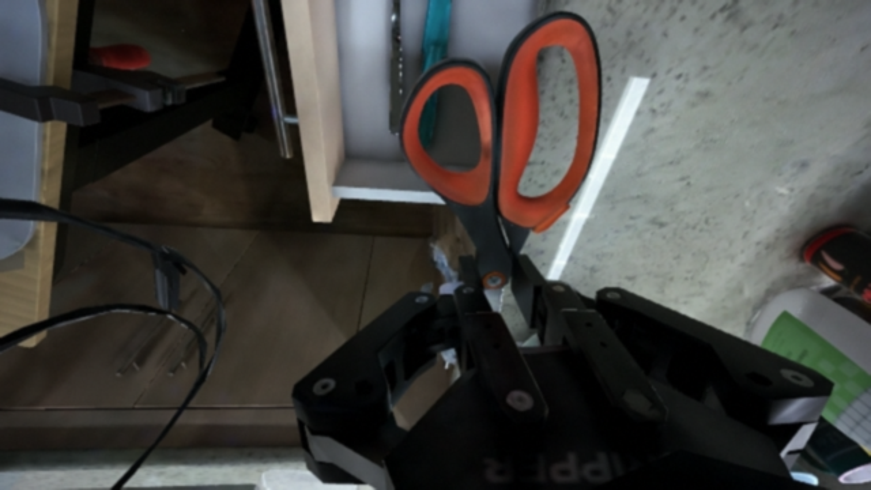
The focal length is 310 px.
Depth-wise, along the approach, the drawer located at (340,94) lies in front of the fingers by 21.2 centimeters.
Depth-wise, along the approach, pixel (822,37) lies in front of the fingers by 8.9 centimeters.
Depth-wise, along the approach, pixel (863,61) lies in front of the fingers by 9.4 centimeters.
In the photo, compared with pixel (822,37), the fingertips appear lower.
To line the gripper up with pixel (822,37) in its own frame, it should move 22.9 centimeters to the right and 12.8 centimeters up.
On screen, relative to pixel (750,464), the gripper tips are higher.
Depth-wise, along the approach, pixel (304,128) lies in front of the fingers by 12.4 centimeters.
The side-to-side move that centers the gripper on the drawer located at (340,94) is 12.6 centimeters to the left.
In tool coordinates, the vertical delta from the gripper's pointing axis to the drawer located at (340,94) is 10.4 centimeters up.
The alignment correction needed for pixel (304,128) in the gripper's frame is 13.6 centimeters to the left and 7.1 centimeters up.
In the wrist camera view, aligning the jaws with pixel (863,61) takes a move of 27.0 centimeters to the right and 11.5 centimeters up.
